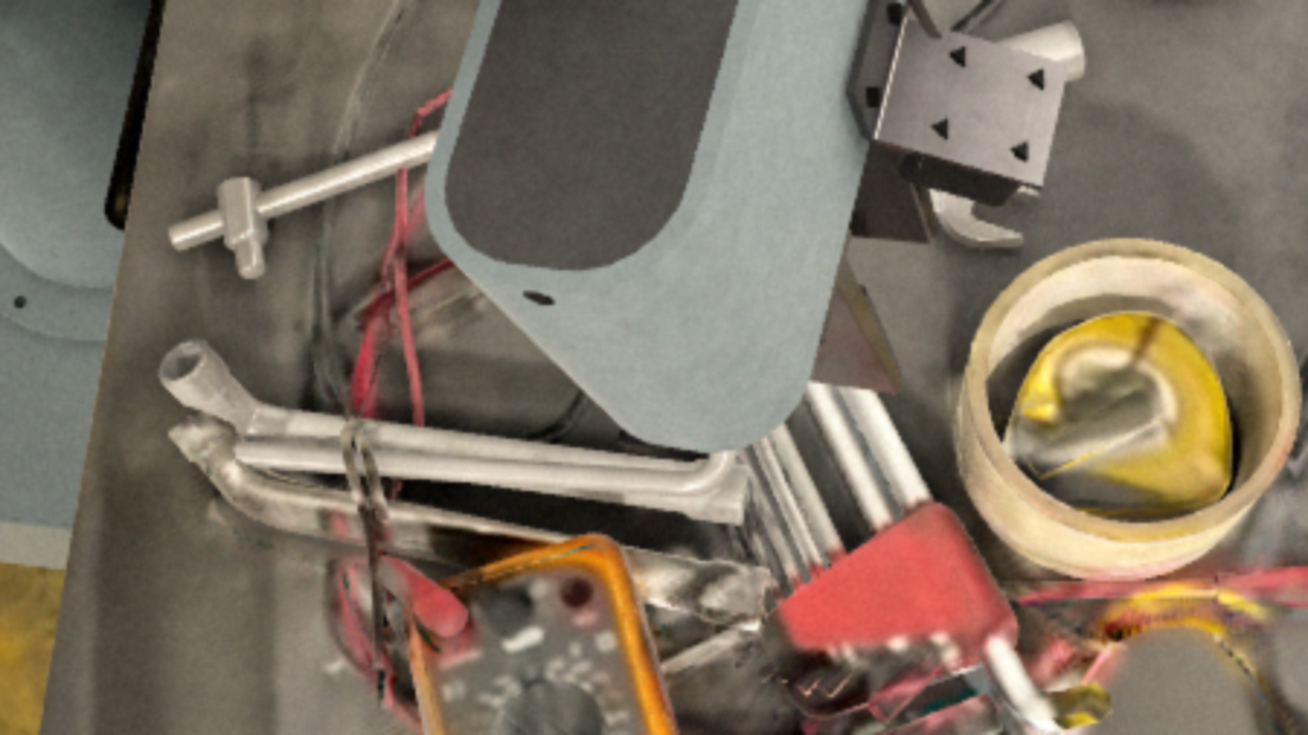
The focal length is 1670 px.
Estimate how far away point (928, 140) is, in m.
0.323
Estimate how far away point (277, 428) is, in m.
0.533
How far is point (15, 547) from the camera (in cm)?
114.2
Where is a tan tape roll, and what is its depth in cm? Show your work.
Position in the image: (1103, 556)
Opposite edges: (994, 531), (1243, 282)
Size in the image = sqrt((1243 - 994)^2 + (531 - 282)^2) = 352 px
Physical size ≈ 9.9 cm
Depth = focal length * physical size / size in the image = 1670 * 9.9 / 352 = 47.0 cm
